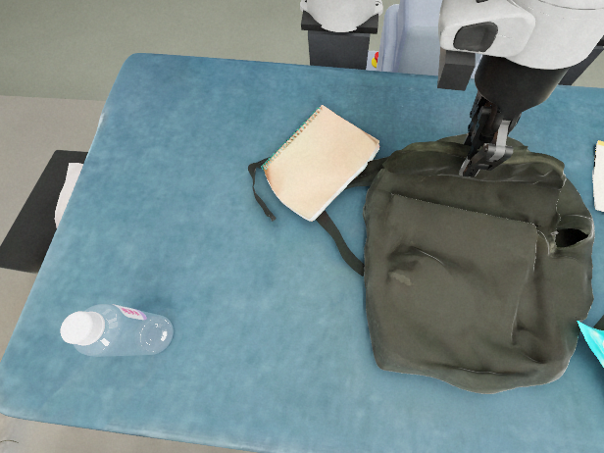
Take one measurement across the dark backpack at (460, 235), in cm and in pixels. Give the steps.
Real span ≈ 36.5 cm
Endpoints: (421, 142), (525, 387)
Span in pixels = sqrt((525 - 421)^2 + (387 - 142)^2) = 266 px
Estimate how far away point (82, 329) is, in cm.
32.8
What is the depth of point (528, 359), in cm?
44.3
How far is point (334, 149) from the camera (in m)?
0.588
